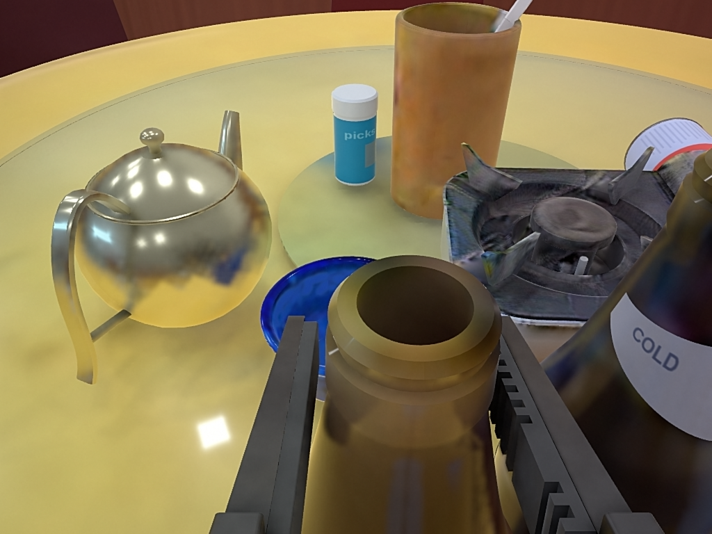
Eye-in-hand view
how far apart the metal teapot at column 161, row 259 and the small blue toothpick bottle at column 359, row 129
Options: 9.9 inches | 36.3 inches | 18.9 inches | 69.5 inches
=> 9.9 inches
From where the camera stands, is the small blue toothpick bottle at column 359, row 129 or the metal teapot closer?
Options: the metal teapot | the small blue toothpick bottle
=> the metal teapot
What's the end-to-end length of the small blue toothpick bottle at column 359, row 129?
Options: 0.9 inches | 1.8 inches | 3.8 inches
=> 3.8 inches
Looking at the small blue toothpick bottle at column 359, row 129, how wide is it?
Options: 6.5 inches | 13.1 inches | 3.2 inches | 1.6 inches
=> 1.6 inches
